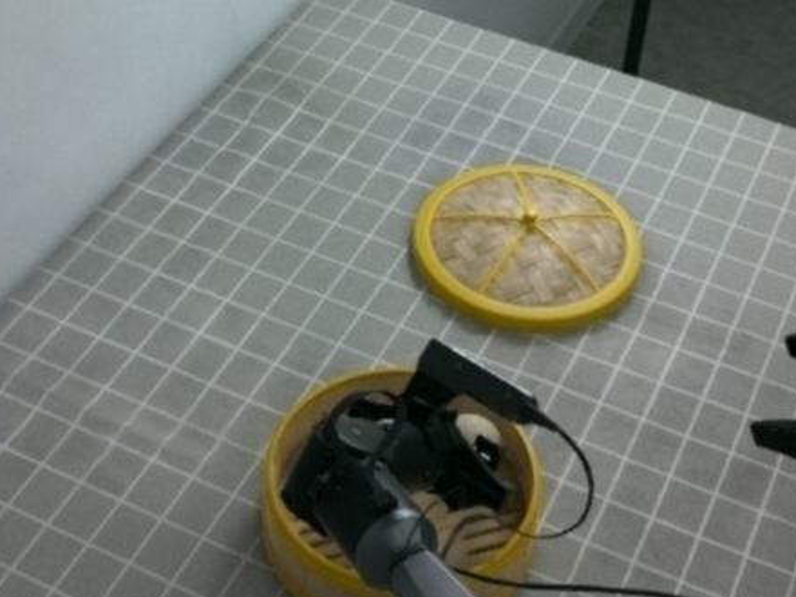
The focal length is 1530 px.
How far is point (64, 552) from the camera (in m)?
1.208
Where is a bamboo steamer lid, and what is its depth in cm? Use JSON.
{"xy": [474, 221], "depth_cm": 147.7}
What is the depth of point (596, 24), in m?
3.119
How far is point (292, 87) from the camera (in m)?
1.682
